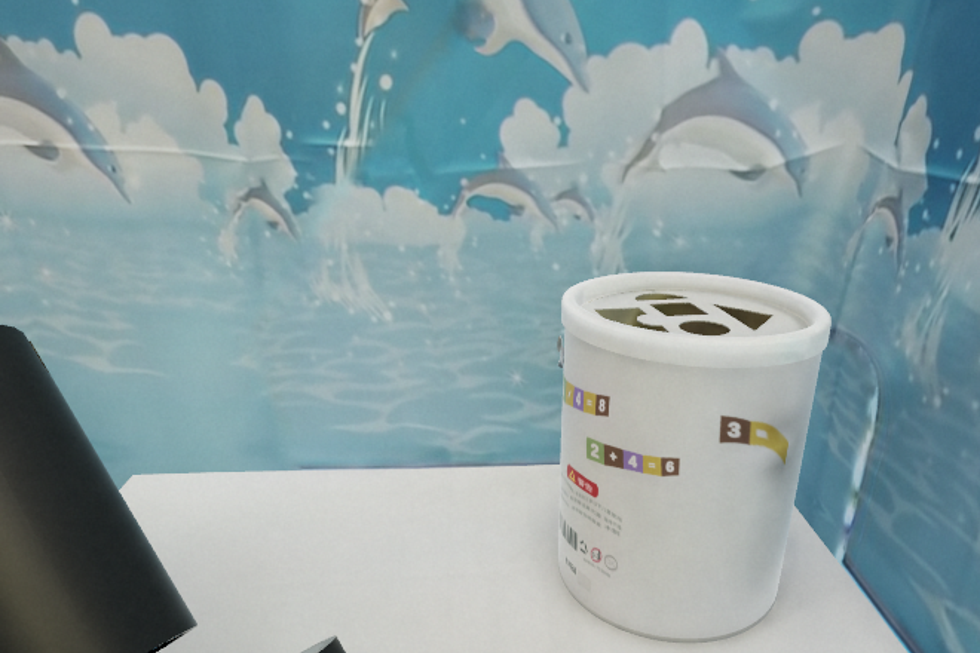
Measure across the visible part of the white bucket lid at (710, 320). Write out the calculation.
True size ~ 16.6 cm
Opposite edges: (561, 310), (829, 329)
Apparent size = sqrt((829 - 561)**2 + (329 - 310)**2) = 269 px
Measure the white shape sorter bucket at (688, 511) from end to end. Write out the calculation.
True size ~ 16.2 cm
Opposite edges: (559, 481), (794, 501)
Apparent size = sqrt((794 - 559)**2 + (501 - 481)**2) = 236 px
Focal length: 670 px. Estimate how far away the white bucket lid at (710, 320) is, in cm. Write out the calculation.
Distance = focal length * true size / apparent size = 670 * 16.6 / 269 = 41.3 cm
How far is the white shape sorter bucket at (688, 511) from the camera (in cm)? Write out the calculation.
Distance = focal length * true size / apparent size = 670 * 16.2 / 236 = 46.0 cm
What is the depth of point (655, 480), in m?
0.420
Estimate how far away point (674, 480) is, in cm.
41.6
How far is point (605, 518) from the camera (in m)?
0.451
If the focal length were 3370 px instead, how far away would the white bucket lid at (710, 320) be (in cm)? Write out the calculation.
Distance = focal length * true size / apparent size = 3370 * 16.6 / 269 = 208.0 cm
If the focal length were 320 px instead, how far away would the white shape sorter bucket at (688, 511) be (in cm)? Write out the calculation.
Distance = focal length * true size / apparent size = 320 * 16.2 / 236 = 22.0 cm
